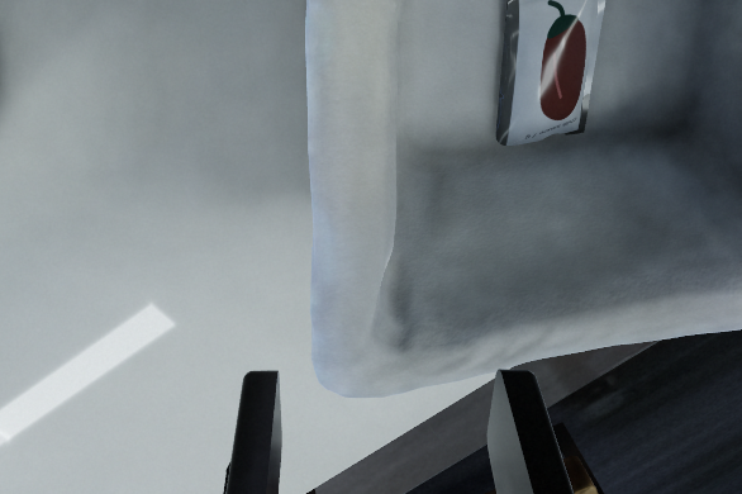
gripper lateral delta to the small packet (centimetres; count right as positive):
5.9
the small packet depth along approach from the fingertips (centimetres):
14.7
side offset from the gripper to the spot at pixel <680, 133> (centimetres; positive means right):
12.0
the spot at pixel <37, 57> sideways distance from gripper (centimetres; positive means right):
-10.4
